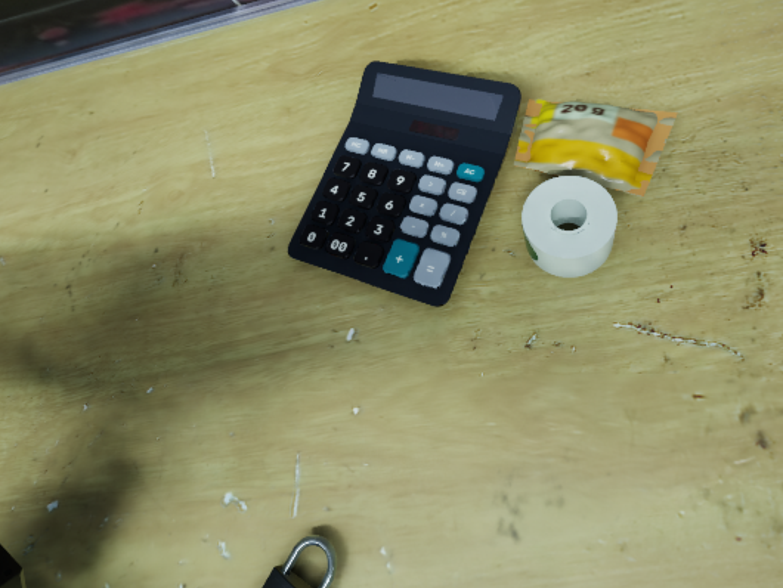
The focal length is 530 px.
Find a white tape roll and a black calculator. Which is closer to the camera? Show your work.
White tape roll: at (559, 207), depth ~ 30.5 cm
Black calculator: at (415, 166), depth ~ 34.9 cm
Compare the depths: 30.5 < 34.9
Closer to the camera: white tape roll
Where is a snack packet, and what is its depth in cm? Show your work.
Pixel: (588, 133)
Edge pixels: (523, 121), (660, 155)
Apparent span = sqrt((660 - 523)**2 + (155 - 121)**2) = 141 px
Real span ~ 9.1 cm
Depth = focal length * real span / apparent span = 530 * 9.1 / 141 = 34.2 cm
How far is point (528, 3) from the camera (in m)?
0.411
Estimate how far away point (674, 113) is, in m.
0.338
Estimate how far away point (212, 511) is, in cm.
29.8
